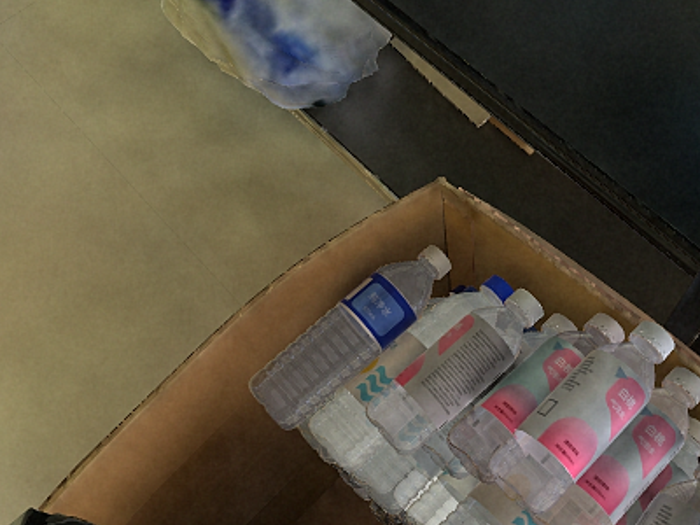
[INFO] estimated depth of the peach soda bottle at (492,333): 64.7 cm
[INFO] depth to the surface at (517,72): 76.5 cm
[INFO] distance camera to the clear bottle at (312,378): 71.7 cm
[INFO] distance the surface at (352,121) to the clear bottle at (312,378): 58.5 cm
[INFO] the surface at (636,482) z-depth: 58.8 cm
